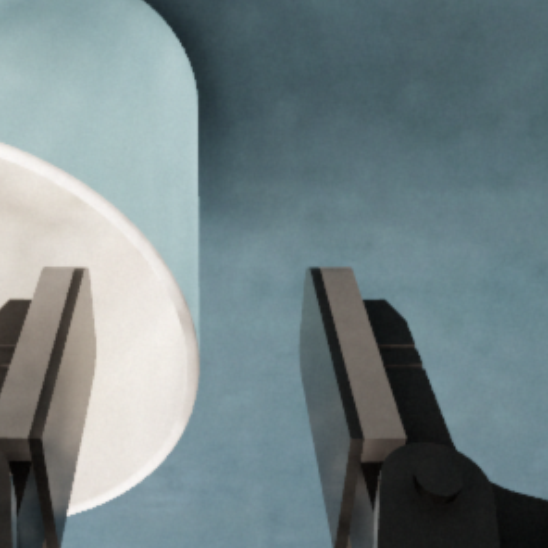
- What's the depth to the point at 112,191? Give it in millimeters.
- 104 mm or so.
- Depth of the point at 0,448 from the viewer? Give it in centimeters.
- Somewhere near 9.0 cm.
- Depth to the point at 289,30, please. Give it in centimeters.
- About 18.9 cm from the camera.
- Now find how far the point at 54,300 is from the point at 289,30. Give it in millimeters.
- About 109 mm.
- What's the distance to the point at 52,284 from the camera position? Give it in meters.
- Around 0.113 m.
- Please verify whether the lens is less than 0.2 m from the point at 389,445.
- Yes
